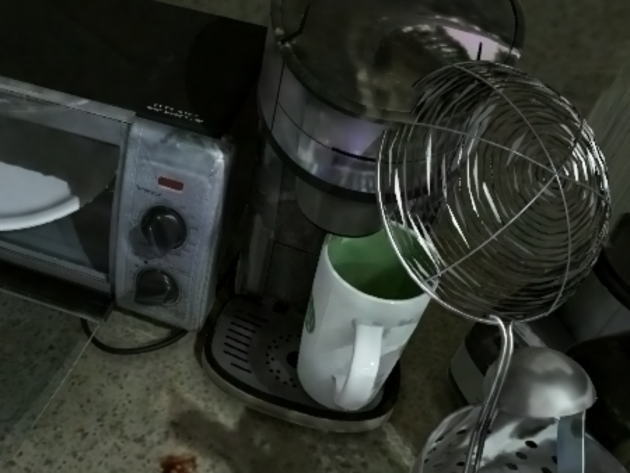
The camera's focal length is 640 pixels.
the silver ladle at x=528, y=395 camera range (cm): 36
the point at x=377, y=107 camera range (cm): 35
the coffee maker drip plate at x=284, y=322 z distance from camera (cm): 60
the silver round strainer at x=494, y=385 depth (cm): 37
lens-to-point at x=289, y=372 distance (cm): 56
range the silver round strainer at x=494, y=385 to the coffee maker drip plate at x=284, y=322 (cm): 26
